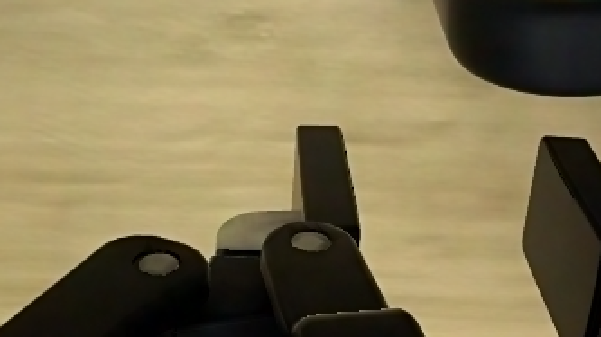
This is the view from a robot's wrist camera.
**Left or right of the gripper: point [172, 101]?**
left

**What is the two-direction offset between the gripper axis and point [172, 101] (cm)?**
left: 5.5, then down: 3.5

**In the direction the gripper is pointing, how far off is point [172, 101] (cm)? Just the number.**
12.5

